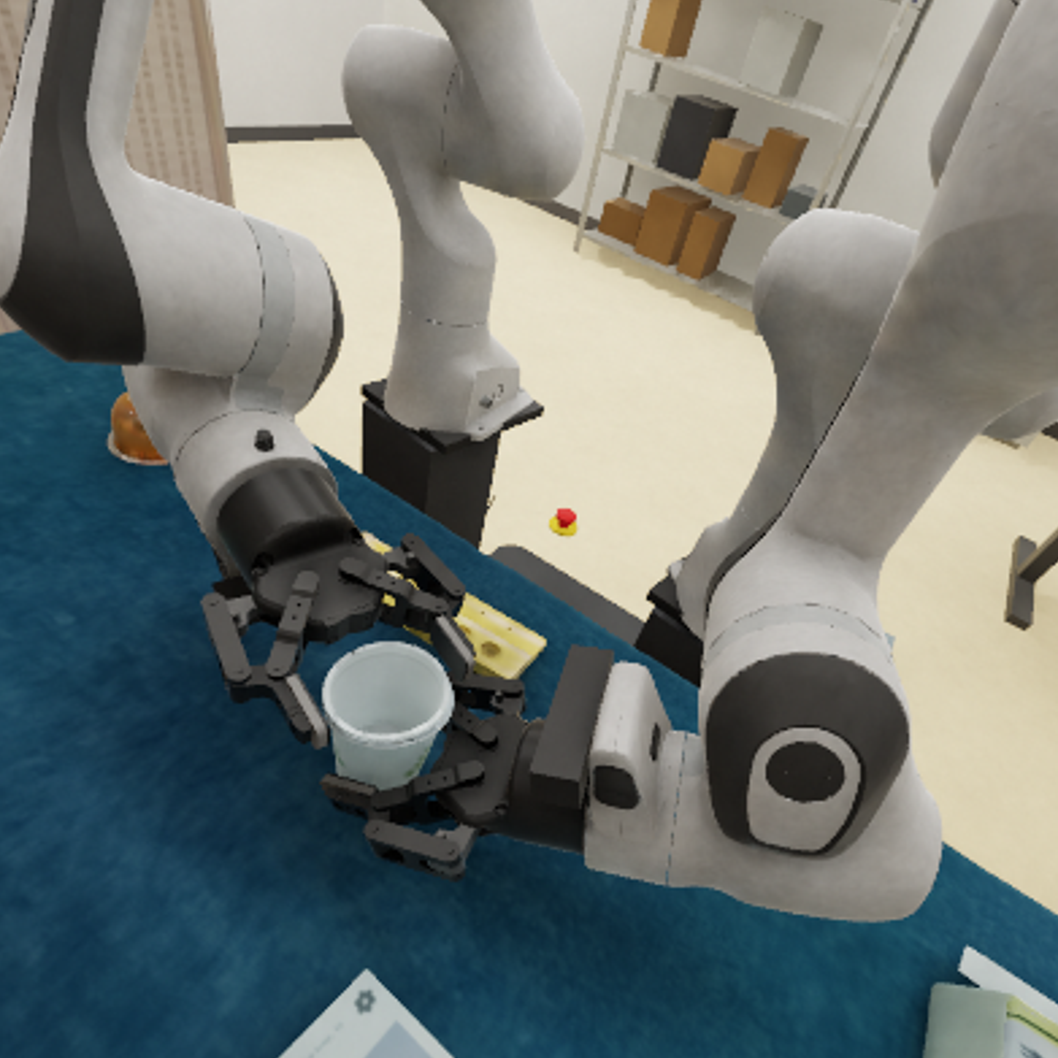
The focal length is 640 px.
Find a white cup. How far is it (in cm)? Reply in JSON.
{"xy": [385, 688], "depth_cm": 42.2}
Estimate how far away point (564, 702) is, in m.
0.342
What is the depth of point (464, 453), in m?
0.896
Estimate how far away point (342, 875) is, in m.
0.455
